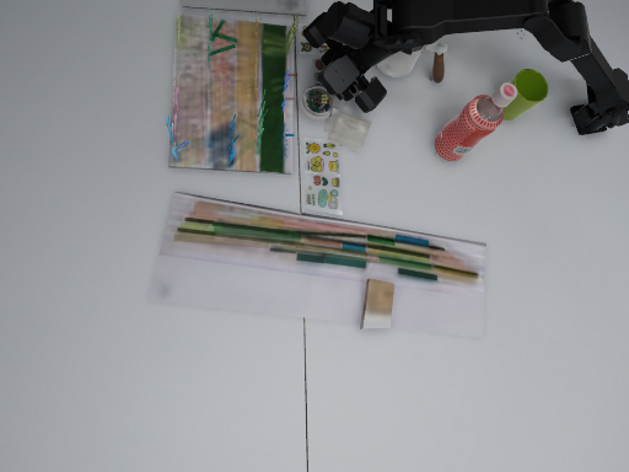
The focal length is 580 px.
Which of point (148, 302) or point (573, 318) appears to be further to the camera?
point (573, 318)

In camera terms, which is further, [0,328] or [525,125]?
[525,125]

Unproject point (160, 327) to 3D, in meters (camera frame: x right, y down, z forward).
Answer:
(-0.254, 0.151, 0.962)

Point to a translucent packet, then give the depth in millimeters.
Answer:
[349, 133], 1110 millimeters

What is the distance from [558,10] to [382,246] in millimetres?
476

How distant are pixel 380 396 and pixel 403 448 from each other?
9.3 cm

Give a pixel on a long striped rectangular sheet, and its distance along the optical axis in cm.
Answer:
[195,251], 99.9 cm

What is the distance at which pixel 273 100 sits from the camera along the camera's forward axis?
42.96 inches

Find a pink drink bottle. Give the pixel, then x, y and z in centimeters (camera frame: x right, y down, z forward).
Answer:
[476,117], at (27.6, -20.2, 99.6)

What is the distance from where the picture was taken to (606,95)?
1.078 metres

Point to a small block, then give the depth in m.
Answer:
(372,320), 1.009 m

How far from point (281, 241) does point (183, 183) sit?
0.660 ft

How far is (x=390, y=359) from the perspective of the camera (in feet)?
3.358

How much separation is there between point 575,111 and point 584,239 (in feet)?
0.892

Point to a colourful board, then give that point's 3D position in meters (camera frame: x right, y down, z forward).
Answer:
(241, 112), at (-0.134, -0.227, 1.073)

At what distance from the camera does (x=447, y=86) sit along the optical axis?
1.184 meters

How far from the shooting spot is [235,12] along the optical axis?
3.712 feet

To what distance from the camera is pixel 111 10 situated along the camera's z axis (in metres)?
1.083

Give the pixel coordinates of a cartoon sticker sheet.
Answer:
(324,154)

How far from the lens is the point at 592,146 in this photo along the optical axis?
1.216 m

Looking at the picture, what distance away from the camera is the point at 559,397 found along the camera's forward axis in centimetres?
106.7

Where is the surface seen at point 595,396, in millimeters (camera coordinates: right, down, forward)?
(520, 297, 1081)

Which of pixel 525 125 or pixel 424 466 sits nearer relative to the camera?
pixel 424 466
